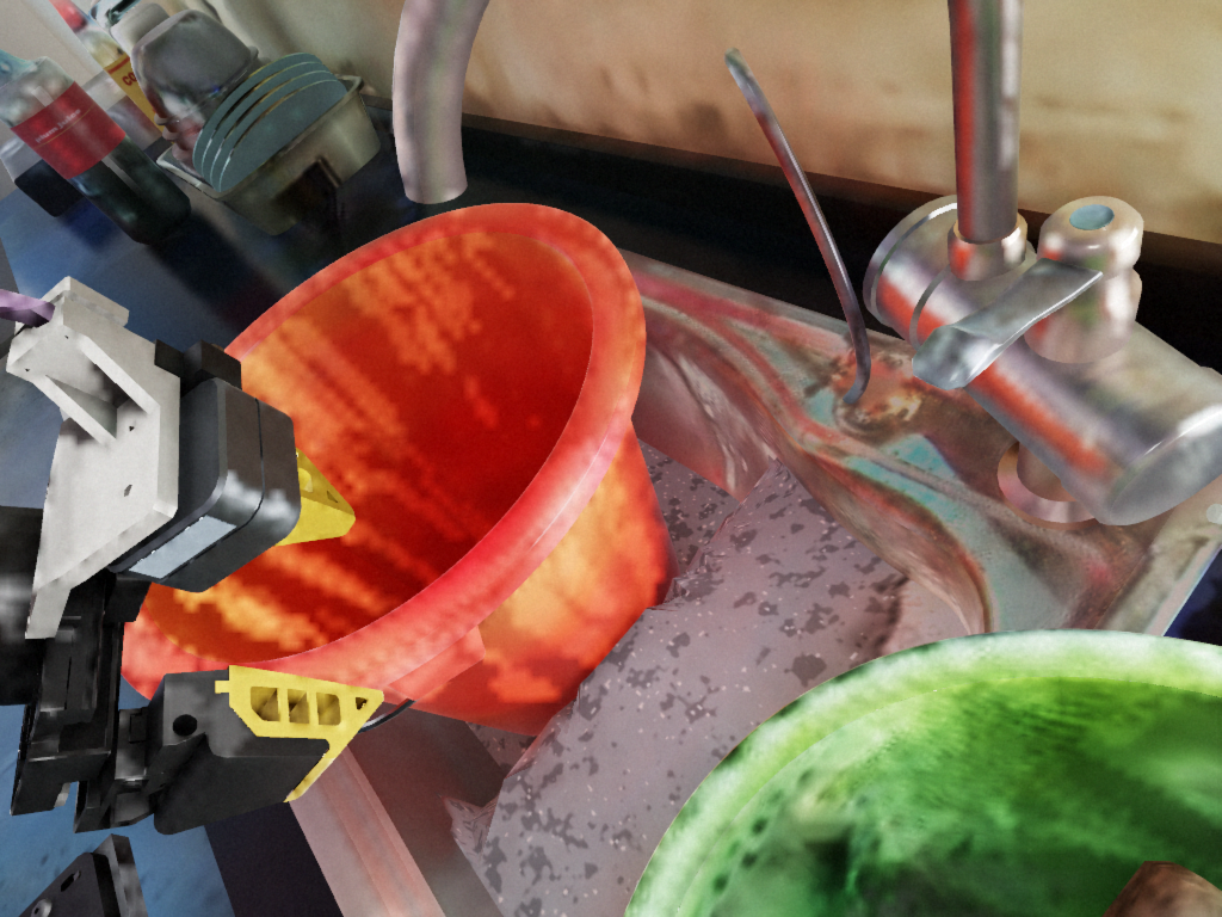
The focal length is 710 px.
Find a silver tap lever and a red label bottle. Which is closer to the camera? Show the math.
Silver tap lever: at (1025, 303), depth ≈ 21.9 cm
Red label bottle: at (112, 188), depth ≈ 100.0 cm
Compare the depths: 21.9 < 100.0
Answer: silver tap lever
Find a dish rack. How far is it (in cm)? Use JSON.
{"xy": [281, 177], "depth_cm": 85.7}
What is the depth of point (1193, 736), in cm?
20.4
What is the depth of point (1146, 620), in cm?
28.7
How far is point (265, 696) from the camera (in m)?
0.215
